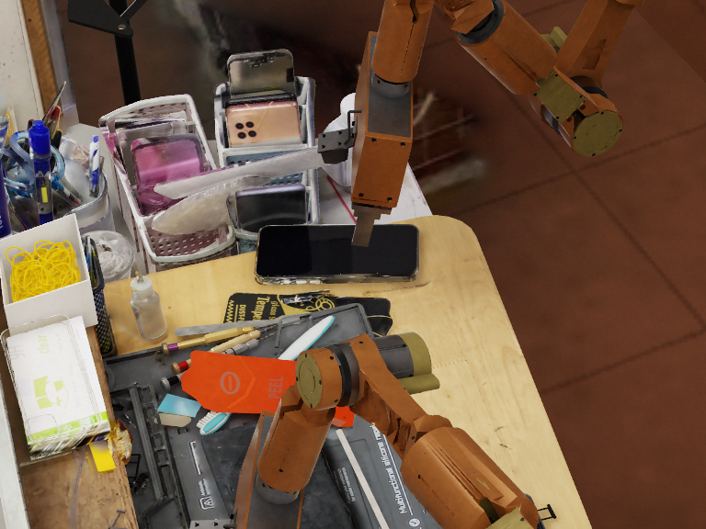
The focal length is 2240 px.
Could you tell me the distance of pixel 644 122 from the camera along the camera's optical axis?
3638 mm

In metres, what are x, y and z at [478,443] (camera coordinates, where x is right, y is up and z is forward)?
(0.117, -0.166, 2.088)

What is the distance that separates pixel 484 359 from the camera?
7.108 feet

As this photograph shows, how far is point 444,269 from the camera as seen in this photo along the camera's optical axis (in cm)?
226.2

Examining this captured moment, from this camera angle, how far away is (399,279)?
2246 mm

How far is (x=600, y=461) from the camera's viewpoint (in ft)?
10.210

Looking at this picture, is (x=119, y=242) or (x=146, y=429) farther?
(x=119, y=242)

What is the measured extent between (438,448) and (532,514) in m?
0.084

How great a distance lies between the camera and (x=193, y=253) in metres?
2.375

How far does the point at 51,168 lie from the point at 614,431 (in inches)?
42.79

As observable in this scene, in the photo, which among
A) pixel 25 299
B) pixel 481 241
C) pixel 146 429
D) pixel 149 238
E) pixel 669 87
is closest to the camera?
pixel 25 299

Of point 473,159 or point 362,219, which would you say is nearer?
point 362,219

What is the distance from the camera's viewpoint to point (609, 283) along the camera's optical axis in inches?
132.67

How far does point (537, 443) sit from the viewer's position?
6.839 ft

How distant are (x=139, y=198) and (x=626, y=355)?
1125mm

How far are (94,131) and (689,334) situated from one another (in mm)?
1099

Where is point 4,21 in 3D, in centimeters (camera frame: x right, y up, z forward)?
(-37.8, 26.3, 243.1)
